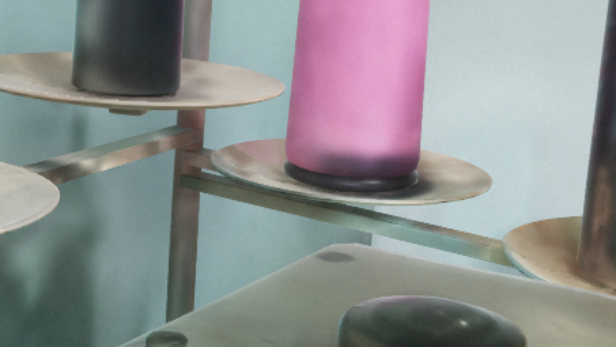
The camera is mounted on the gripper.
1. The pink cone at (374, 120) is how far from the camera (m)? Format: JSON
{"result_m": 0.534}
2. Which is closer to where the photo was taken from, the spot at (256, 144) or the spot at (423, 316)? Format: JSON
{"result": "spot at (423, 316)"}
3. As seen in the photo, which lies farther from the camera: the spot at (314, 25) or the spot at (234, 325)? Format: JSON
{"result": "spot at (314, 25)"}
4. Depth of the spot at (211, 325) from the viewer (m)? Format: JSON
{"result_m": 0.231}
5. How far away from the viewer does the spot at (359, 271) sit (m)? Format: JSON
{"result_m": 0.272}
